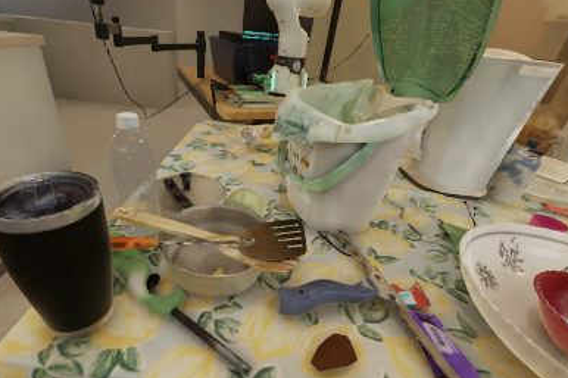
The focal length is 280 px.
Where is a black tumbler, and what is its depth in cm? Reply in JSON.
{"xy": [49, 216], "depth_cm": 22.3}
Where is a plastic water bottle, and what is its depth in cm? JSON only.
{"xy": [137, 186], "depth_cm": 41.0}
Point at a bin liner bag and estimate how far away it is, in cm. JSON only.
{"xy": [297, 118], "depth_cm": 44.6}
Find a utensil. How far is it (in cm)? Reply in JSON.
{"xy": [371, 287], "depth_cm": 36.8}
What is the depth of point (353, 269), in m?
0.44
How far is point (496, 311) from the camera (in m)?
0.30
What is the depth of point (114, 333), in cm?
31.9
